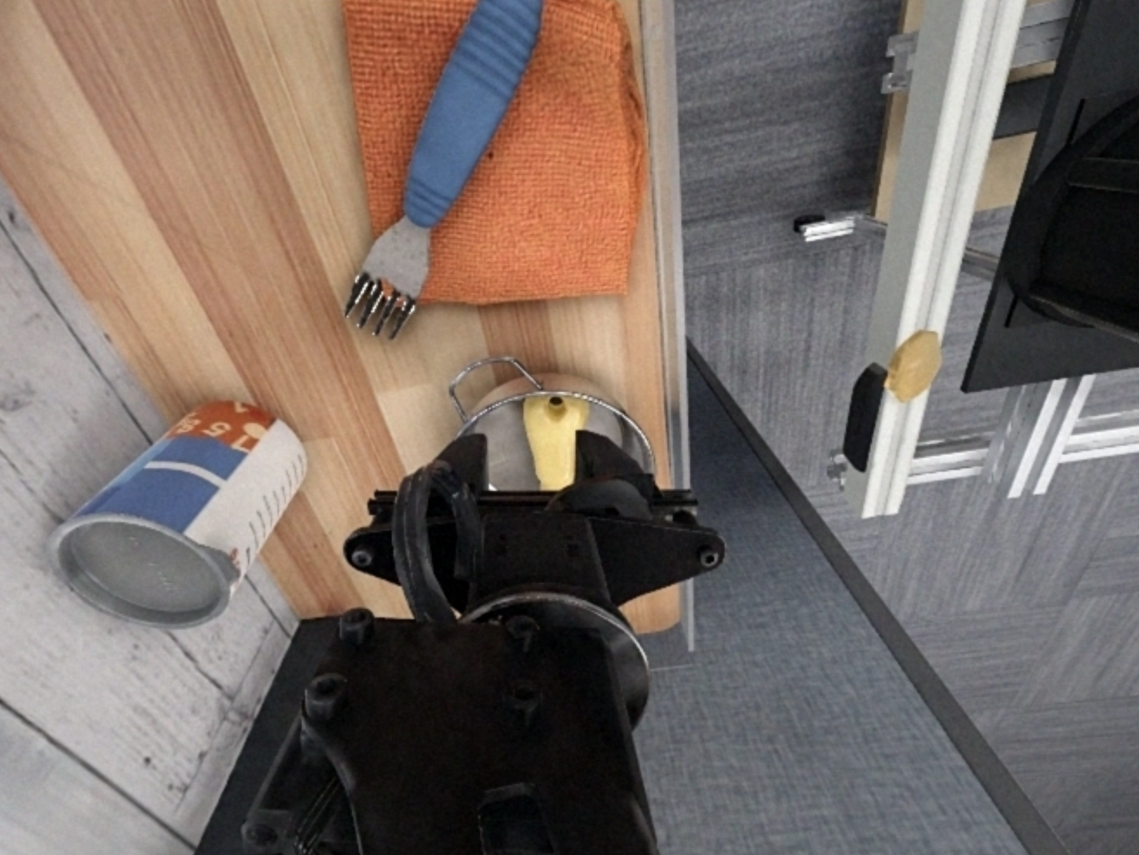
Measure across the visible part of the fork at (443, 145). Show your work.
Physical size ≈ 2.1 cm
Edge pixels: (419, 134), (478, 161)
Size in the image = √((478 − 419)² + (161 − 134)²) = 65 px
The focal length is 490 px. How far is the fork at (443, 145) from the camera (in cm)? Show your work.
Distance = focal length × physical size / size in the image = 490 × 2.1 / 65 = 15.8 cm
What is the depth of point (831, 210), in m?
0.757
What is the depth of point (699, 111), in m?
0.691
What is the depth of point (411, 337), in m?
0.221
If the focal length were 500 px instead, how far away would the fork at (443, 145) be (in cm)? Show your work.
Distance = focal length × physical size / size in the image = 500 × 2.1 / 65 = 16.2 cm
